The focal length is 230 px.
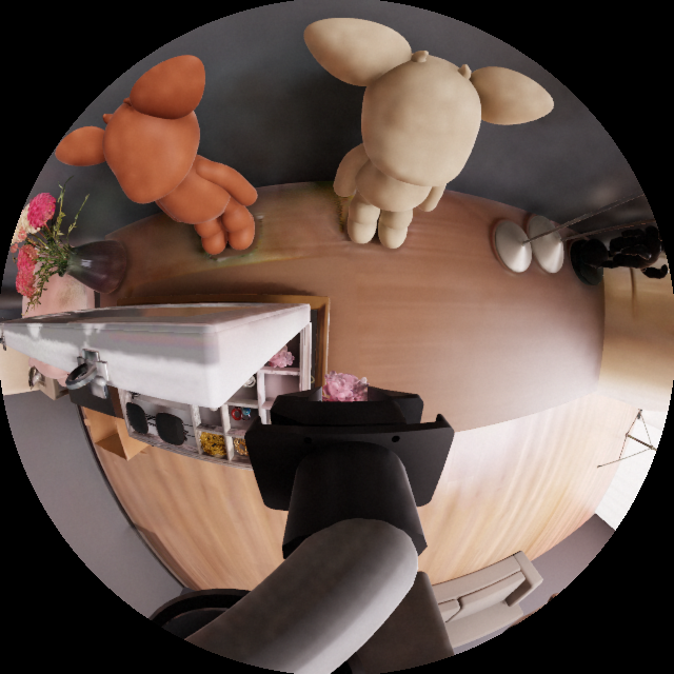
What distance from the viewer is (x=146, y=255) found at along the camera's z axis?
0.983 ft

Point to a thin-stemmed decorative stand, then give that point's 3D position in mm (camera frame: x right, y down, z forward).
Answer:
(518,244), at (298, -151, 281)

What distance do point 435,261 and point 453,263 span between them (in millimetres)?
30

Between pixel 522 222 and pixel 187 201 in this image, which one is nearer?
pixel 187 201

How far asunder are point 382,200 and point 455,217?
0.187 meters

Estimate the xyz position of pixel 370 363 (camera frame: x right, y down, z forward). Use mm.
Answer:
(46, 37, 322)

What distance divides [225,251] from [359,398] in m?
0.278

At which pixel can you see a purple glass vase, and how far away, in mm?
(98, 274), 241 mm

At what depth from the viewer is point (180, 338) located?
0.045 meters

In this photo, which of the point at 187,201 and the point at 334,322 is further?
the point at 334,322

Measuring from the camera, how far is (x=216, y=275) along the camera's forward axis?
0.306 meters

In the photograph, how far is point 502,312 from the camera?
31.6 cm

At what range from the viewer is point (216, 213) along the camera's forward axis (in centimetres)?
20.6

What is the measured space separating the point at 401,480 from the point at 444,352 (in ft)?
0.907

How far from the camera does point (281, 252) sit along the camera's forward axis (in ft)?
0.999

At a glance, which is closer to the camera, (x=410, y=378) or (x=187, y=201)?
(x=187, y=201)

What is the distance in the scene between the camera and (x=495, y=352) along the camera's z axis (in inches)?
12.69

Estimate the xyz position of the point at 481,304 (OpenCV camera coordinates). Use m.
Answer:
(0.226, -0.050, 0.314)

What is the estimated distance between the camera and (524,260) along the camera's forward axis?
293 mm
